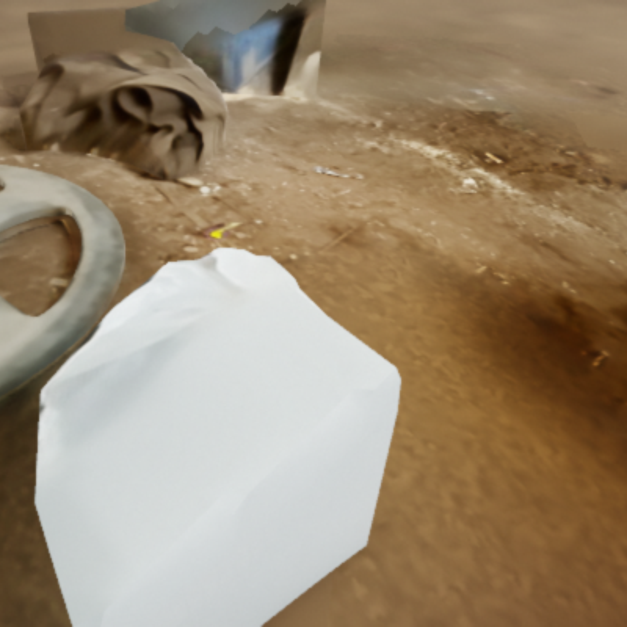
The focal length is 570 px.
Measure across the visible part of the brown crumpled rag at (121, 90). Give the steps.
Actual span ~ 27.9 cm
Opposite edges: (36, 82), (224, 100)
Span in the image = sqrt((224 - 36)**2 + (100 - 82)**2) = 189 px
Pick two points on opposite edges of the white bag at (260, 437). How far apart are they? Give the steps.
Actual span ~ 18.2 cm
Opposite edges: (38, 437), (391, 437)
Span in the image = 391 - 38 = 353 px
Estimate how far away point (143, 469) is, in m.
0.259
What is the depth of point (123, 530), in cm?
23.7
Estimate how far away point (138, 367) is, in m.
0.310
